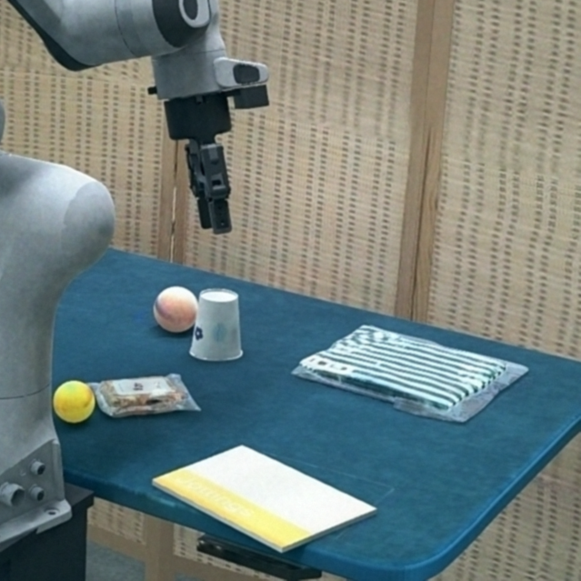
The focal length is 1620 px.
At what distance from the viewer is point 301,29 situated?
2.651 metres

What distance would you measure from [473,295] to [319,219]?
29.2 centimetres

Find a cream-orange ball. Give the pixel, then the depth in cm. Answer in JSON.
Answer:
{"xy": [172, 315], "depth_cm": 228.3}

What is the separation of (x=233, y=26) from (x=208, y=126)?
0.858 meters

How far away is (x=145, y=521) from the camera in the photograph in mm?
3061

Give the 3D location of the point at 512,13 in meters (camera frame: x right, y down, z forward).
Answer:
(0.342, -0.427, 2.500)

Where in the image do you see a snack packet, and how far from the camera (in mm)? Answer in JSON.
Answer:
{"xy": [107, 398], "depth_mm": 2031}

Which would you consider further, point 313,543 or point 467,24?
point 467,24

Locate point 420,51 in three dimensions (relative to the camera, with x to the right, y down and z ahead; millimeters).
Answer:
(207, -380, 2580)

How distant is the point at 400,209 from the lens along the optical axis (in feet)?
8.764

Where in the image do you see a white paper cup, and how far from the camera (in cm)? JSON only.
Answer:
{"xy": [221, 313], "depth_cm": 220.9}

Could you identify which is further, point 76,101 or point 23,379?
point 76,101

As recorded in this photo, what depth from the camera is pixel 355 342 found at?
227.0cm

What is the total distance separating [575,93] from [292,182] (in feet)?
1.681

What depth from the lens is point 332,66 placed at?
104.29 inches

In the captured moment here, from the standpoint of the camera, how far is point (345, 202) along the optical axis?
106.59 inches

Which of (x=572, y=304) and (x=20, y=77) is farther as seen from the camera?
(x=20, y=77)

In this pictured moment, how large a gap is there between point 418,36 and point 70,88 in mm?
679

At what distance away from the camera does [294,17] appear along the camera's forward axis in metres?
2.650

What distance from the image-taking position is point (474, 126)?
2.578 meters

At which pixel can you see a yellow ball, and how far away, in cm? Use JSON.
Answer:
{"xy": [73, 404], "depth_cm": 197.7}
